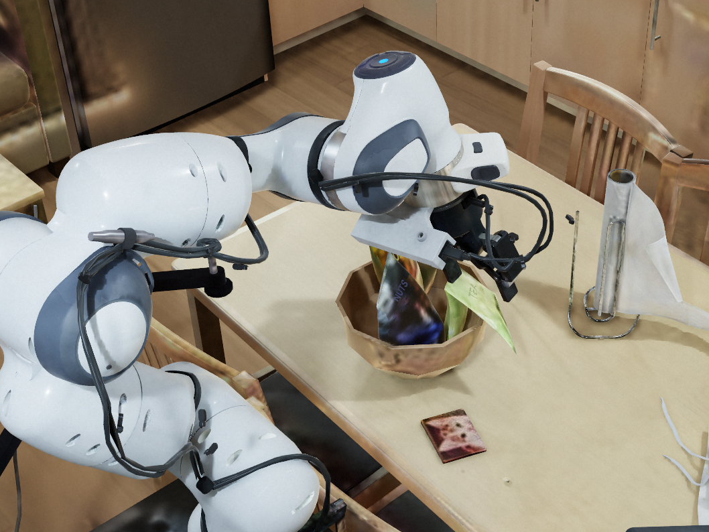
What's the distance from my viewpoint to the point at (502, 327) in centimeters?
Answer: Roughly 197cm.
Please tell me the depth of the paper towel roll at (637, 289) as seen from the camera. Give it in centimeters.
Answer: I'd say 211cm.
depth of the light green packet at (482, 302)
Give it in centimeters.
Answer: Approximately 197cm.
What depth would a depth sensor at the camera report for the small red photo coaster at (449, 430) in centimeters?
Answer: About 196cm from the camera.
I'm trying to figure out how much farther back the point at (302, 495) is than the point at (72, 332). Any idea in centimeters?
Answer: Estimated 25cm.
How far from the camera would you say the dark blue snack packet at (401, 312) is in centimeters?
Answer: 191cm.
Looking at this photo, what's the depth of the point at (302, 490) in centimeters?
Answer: Close to 125cm.
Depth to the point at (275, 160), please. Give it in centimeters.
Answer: The camera is 134cm from the point at (275, 160).
